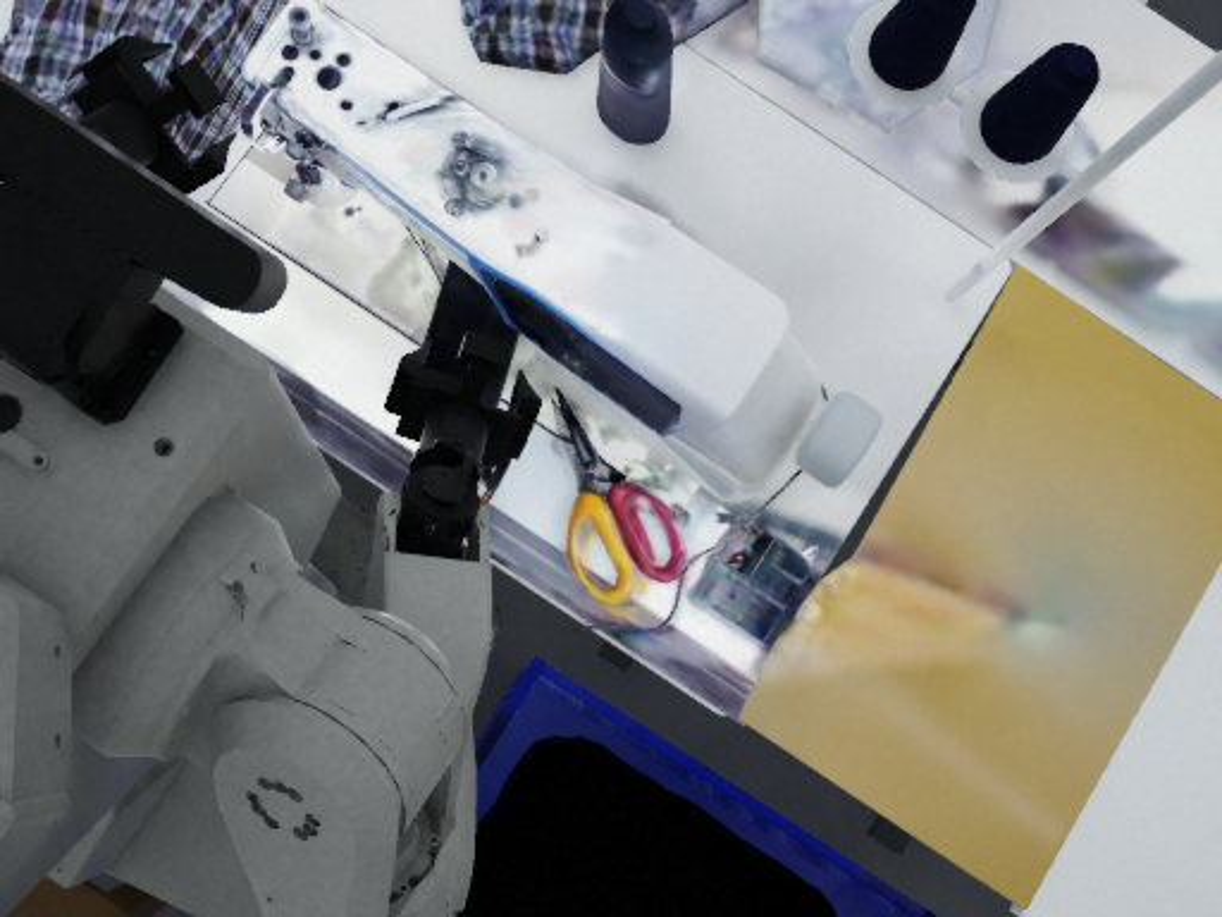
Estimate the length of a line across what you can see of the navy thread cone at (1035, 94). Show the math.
True size ≈ 5.6 cm
Opposite edges: (1016, 76), (1069, 128)
Size in the image = √((1069 − 1016)² + (128 − 76)²) = 74 px
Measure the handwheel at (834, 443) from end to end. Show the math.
True size ≈ 7.8 cm
Opposite edges: (812, 477), (863, 400)
Size in the image = √((863 − 812)² + (477 − 400)²) = 92 px
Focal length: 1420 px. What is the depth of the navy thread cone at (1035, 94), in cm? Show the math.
Depth = focal length × true size ÷ size in the image = 1420 × 5.6 ÷ 74 = 107.5 cm
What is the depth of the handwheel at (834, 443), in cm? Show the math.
Depth = focal length × true size ÷ size in the image = 1420 × 7.8 ÷ 92 = 120.4 cm
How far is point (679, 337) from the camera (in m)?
1.156
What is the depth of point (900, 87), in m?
1.111
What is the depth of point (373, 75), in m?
1.169
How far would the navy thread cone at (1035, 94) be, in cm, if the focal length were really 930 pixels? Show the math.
Depth = focal length × true size ÷ size in the image = 930 × 5.6 ÷ 74 = 70.4 cm
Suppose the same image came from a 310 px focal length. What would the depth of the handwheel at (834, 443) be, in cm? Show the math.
Depth = focal length × true size ÷ size in the image = 310 × 7.8 ÷ 92 = 26.3 cm
